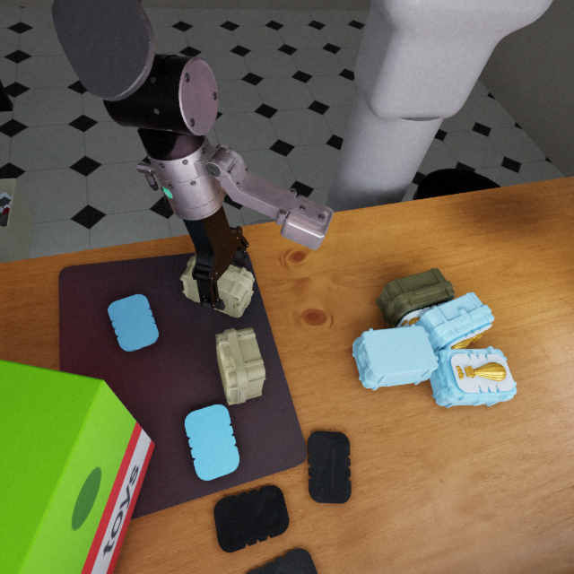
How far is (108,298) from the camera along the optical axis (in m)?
0.56

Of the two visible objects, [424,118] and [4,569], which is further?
[424,118]

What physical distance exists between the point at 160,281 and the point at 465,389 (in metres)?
0.44

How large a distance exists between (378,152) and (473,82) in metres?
0.18

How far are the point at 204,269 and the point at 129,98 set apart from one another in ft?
0.67

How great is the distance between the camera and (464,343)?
541mm

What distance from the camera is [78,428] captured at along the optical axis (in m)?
0.26

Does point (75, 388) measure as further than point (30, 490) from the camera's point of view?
Yes

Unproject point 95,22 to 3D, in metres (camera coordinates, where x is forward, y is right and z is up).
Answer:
(0.280, -0.136, 0.187)

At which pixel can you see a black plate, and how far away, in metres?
[333,473], 0.468 metres

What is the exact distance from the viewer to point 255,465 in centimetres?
46.4

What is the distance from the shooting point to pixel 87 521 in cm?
29.7

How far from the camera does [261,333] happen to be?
558 mm

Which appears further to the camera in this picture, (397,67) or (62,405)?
(397,67)

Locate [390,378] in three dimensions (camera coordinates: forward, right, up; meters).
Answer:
(0.506, 0.133, -0.117)

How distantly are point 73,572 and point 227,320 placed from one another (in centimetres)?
32.4

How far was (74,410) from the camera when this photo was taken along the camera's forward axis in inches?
10.34

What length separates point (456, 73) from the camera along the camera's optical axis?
2.043 ft

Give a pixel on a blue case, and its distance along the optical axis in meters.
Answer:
(390, 364), 0.500 meters
